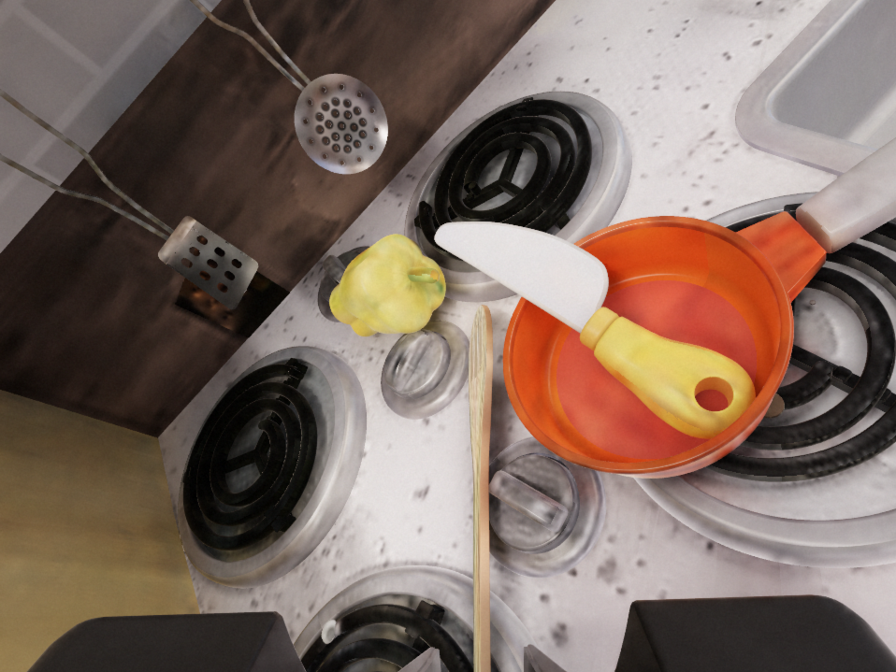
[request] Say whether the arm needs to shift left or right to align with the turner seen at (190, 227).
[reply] left
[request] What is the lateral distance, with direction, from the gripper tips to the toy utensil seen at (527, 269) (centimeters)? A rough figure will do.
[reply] right by 2 cm
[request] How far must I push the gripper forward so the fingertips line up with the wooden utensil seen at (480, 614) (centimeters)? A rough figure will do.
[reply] 3 cm
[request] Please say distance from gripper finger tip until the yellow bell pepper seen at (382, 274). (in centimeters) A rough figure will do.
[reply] 16 cm
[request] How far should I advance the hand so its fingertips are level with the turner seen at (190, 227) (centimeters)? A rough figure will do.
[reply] 16 cm
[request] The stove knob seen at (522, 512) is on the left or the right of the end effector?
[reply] right
